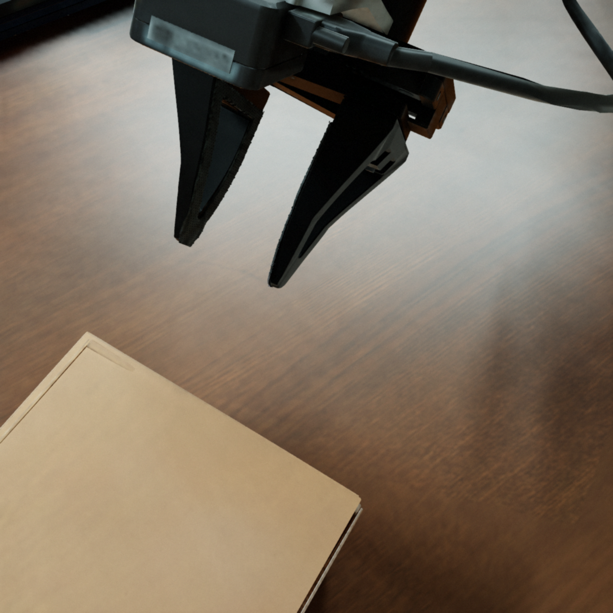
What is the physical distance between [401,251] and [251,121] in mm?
200

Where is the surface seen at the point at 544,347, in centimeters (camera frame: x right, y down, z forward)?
(14.3, 2.5, 48.3)

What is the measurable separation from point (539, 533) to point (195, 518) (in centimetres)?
20.6

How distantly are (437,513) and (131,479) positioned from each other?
18.1 cm

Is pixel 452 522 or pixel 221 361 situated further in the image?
pixel 221 361

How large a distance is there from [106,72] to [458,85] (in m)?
0.254

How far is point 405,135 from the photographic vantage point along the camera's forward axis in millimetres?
301

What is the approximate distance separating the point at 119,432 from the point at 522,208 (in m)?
0.331

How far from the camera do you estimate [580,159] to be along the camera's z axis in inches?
22.39

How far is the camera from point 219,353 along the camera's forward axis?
18.00 inches

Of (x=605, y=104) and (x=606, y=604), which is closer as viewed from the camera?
(x=605, y=104)

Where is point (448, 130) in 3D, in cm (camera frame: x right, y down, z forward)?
(10.1, -12.4, 56.9)

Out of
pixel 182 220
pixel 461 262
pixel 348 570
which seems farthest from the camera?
pixel 461 262

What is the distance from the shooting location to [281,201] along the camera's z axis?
0.519 m

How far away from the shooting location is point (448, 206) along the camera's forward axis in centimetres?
53.3

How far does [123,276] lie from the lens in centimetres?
47.7

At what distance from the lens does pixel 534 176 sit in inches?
21.86

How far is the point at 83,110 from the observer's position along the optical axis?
542mm

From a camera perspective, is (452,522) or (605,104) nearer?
(605,104)

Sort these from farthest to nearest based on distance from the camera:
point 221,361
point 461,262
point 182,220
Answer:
point 461,262, point 221,361, point 182,220

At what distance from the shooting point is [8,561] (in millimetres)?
290

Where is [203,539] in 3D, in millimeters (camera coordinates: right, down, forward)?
(-39, 88, 302)

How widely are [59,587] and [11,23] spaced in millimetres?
428
